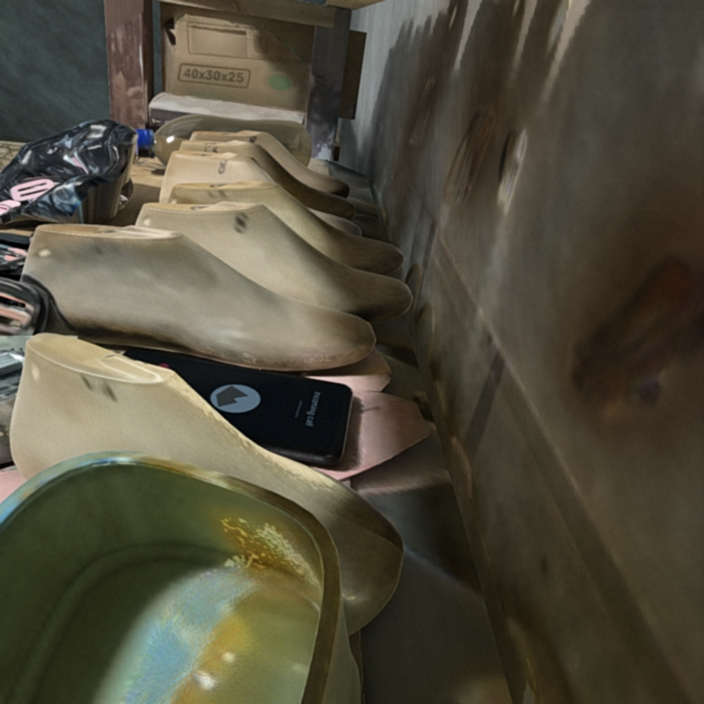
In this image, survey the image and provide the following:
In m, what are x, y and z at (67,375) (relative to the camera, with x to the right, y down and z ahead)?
(-0.119, 0.010, 0.233)

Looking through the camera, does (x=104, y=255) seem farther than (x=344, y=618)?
Yes

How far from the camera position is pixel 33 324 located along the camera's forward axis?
14.24 inches

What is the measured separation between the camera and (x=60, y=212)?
0.527 meters

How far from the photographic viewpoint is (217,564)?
0.208 meters

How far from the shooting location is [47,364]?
0.779ft

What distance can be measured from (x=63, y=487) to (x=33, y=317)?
22.1 centimetres

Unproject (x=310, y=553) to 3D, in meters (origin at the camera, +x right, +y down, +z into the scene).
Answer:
(-0.014, 0.069, 0.191)

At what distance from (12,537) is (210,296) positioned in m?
0.227

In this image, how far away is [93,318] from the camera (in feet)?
1.213

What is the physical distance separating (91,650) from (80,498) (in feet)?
0.155

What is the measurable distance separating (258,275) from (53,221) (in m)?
0.262

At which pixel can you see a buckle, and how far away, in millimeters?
(31, 300), 361 millimeters

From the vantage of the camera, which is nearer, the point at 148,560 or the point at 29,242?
the point at 148,560

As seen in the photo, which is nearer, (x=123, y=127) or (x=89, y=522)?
(x=89, y=522)

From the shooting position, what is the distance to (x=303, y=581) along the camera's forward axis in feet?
0.671

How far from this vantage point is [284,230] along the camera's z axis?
17.63 inches

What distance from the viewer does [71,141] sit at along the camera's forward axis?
0.634 meters
